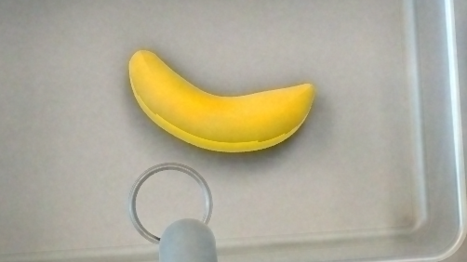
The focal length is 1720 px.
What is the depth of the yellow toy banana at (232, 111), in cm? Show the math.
Actual size ≈ 7.8 cm
Edges: (133, 91), (301, 125)
Size in pixels = sqrt((301 - 133)^2 + (125 - 91)^2) = 171 px
Depth = focal length * actual size / size in pixels = 1720 * 7.8 / 171 = 78.5 cm
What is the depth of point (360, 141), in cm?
80.9
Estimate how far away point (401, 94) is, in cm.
81.1
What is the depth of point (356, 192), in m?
0.808
